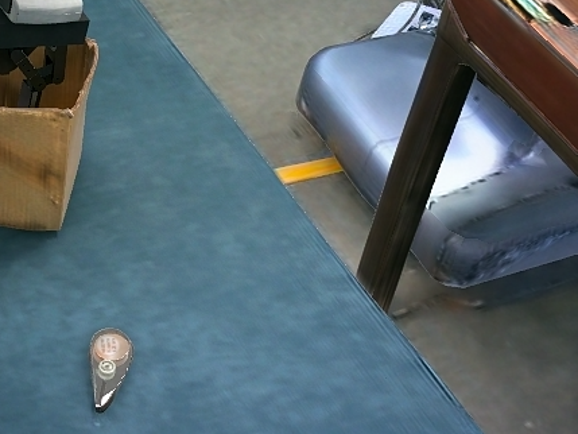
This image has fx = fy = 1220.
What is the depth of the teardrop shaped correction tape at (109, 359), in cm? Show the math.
Physical size ≈ 3.4 cm
Edge pixels: (90, 370), (127, 370)
Size in pixels = 127 - 90 = 37 px
Distance from the camera = focal length · physical size / size in pixels = 1220 · 3.4 / 37 = 112.1 cm
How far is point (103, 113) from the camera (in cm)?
136.2
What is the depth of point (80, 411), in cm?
107.3
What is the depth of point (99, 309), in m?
1.16
